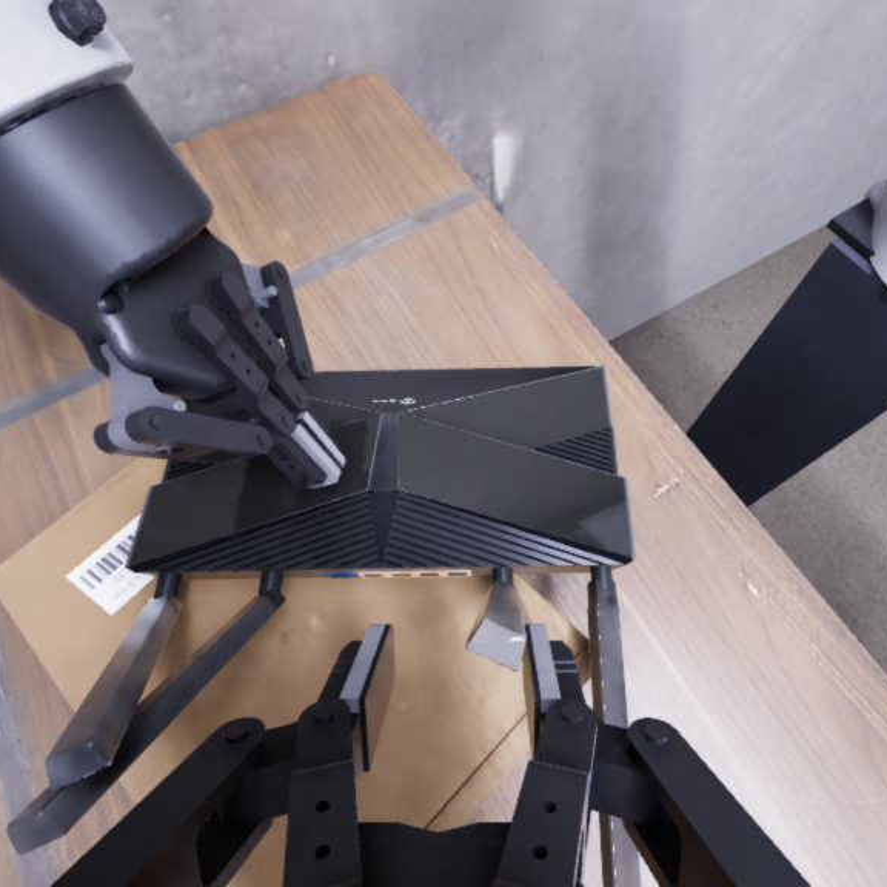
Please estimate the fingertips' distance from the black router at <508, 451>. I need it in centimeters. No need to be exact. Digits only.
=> 15
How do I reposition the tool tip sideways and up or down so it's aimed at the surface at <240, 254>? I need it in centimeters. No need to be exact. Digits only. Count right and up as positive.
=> (-21, 16)
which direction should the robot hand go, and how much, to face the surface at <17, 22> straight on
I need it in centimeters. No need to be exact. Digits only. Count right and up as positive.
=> (-12, 18)
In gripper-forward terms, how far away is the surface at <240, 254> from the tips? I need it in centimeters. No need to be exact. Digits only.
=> 35
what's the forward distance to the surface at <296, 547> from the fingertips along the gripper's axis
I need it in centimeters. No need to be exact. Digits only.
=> 11
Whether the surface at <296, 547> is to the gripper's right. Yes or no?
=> No.
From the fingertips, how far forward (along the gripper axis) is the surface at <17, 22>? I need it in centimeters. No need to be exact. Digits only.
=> 2
